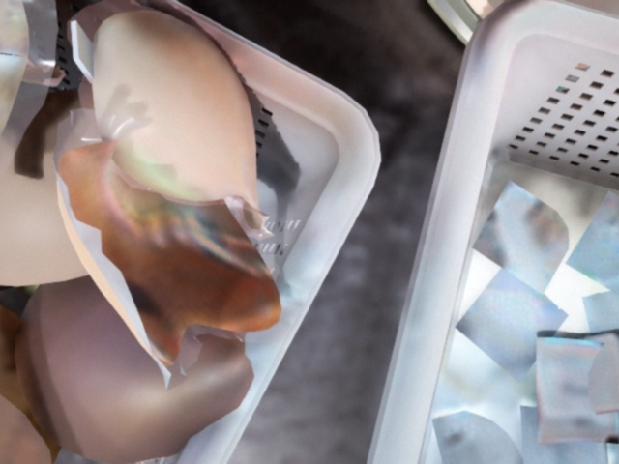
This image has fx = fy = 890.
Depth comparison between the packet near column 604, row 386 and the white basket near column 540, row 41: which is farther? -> packet
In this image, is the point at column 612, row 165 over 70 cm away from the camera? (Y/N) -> N
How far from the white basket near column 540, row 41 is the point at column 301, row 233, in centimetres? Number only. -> 14.3
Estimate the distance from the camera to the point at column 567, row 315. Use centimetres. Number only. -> 50.7
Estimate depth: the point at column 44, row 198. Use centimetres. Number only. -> 38.2
